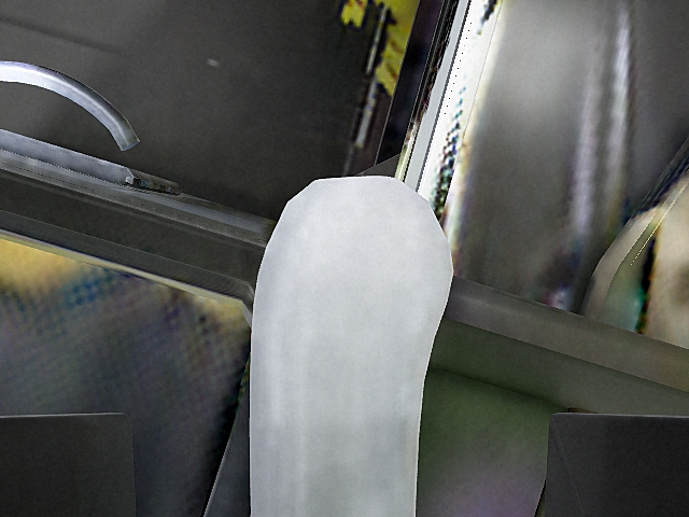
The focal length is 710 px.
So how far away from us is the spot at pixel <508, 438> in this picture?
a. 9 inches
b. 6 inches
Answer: b
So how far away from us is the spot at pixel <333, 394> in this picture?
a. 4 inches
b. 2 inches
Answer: a
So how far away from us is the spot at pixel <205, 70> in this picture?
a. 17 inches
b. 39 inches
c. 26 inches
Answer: b
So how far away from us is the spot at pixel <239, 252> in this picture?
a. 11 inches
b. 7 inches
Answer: b
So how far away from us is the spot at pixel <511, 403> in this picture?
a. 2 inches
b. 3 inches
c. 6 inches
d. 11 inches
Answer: c
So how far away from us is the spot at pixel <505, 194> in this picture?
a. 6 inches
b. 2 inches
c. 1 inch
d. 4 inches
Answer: a
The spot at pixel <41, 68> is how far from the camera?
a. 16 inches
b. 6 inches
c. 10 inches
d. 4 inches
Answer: a
